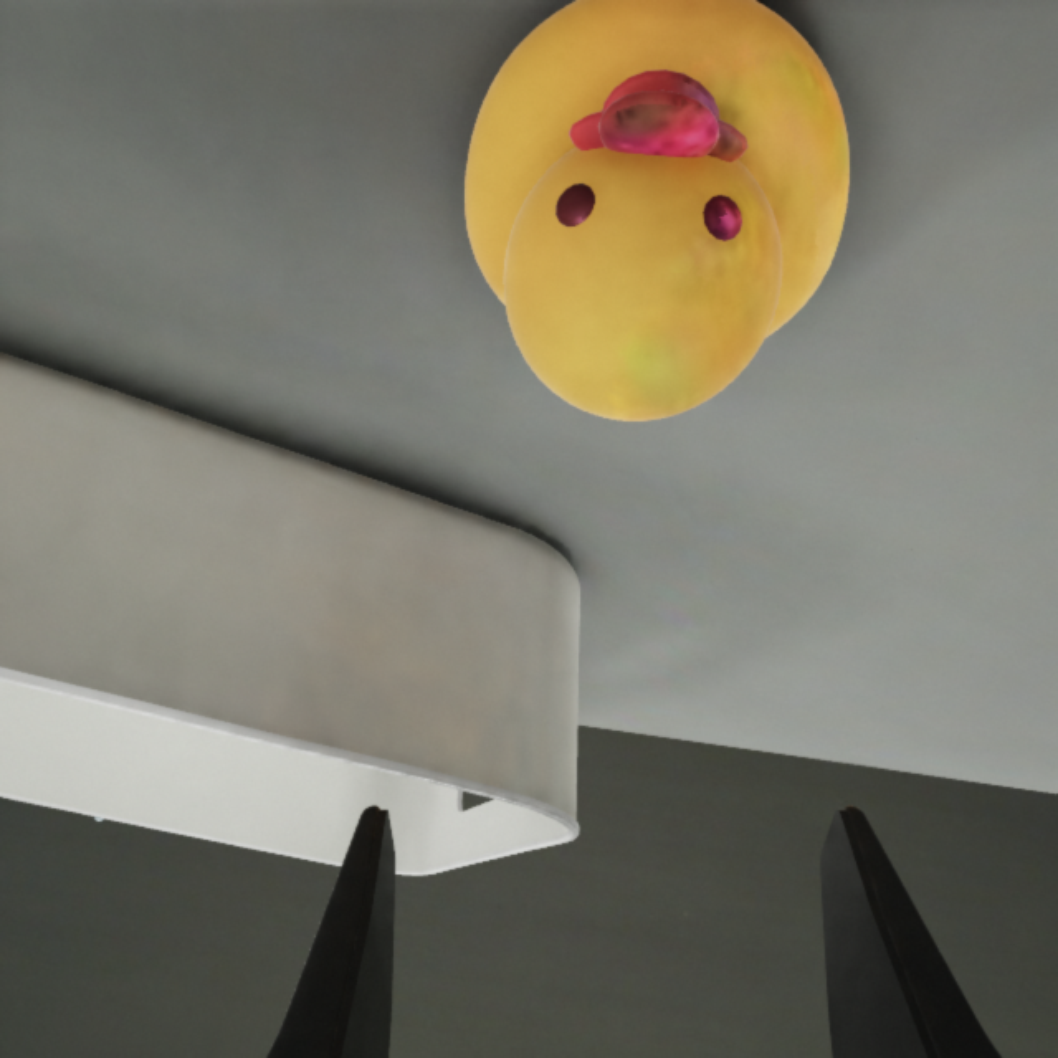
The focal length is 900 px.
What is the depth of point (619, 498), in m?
0.269
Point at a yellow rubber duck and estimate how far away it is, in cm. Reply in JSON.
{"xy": [655, 227], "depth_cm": 10.9}
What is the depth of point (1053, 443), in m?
0.217
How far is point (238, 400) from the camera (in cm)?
25.5
